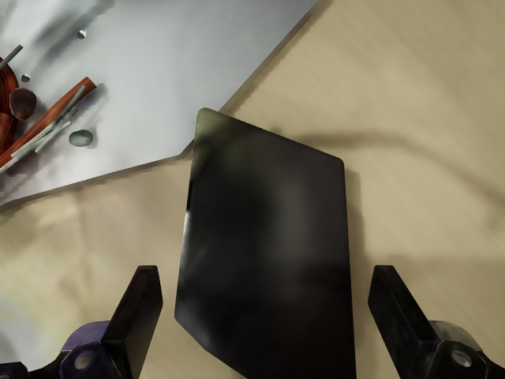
1. Along the approach axis, how far is the spot at (116,203) ahead of the jaws (mm)?
50 mm
2. What planar nudge makes the fingers point straight at the spot at (116,203) (mm)?
left: 86 mm, then up: 6 mm
3. Gripper-to-spot at (49,282) alignment offset, please. (Unit: mm)
left: 123 mm, then down: 34 mm
4. State whether the spot at (25,116) appears left or right of the gripper.
left
5. How far forward is the spot at (25,116), measured from the fingertips along where the gripper points (mm)?
51 mm
6. How much further along its pointing direction must the tool tip go to reach the level of the spot at (49,282) (mm)?
28 mm
